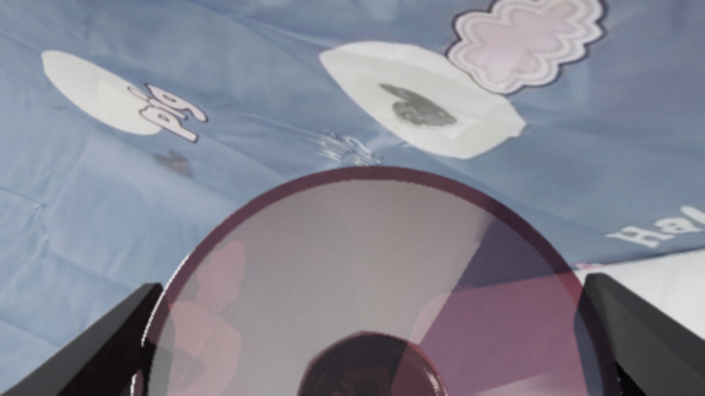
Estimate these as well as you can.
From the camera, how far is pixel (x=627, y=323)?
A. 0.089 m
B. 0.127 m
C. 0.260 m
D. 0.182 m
A.
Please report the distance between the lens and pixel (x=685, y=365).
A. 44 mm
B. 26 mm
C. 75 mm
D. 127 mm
C.
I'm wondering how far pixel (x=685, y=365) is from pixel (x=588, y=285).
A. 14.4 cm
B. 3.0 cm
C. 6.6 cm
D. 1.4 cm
B.
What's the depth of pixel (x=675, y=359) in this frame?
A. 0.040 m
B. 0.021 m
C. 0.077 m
C.
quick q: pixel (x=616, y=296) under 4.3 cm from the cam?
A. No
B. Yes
A.
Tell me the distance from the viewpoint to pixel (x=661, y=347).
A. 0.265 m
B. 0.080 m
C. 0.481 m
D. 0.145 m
B.
